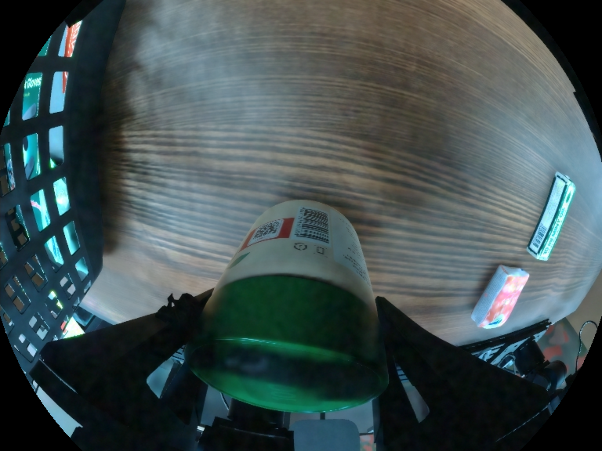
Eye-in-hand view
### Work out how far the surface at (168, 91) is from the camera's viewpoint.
That's 0.106 m.

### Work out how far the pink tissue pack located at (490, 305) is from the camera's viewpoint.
That's 0.157 m.

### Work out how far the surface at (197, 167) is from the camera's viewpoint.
That's 0.131 m.

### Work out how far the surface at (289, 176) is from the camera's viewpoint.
That's 0.132 m.

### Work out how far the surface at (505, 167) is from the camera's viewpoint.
That's 0.115 m.

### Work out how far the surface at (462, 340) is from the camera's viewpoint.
That's 0.223 m.

